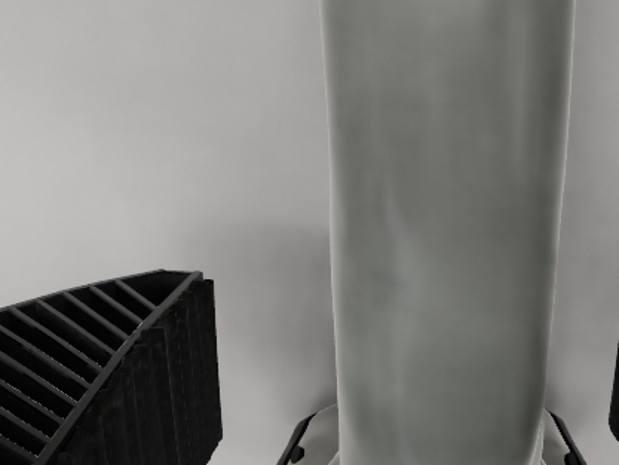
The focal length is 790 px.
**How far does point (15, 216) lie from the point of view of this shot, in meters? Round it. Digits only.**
0.16

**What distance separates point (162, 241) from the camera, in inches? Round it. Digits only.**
6

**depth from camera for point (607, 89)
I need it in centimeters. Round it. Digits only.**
13

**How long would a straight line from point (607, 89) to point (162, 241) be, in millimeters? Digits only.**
93

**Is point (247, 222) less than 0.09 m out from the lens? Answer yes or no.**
No

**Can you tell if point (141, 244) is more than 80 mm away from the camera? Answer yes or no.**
Yes

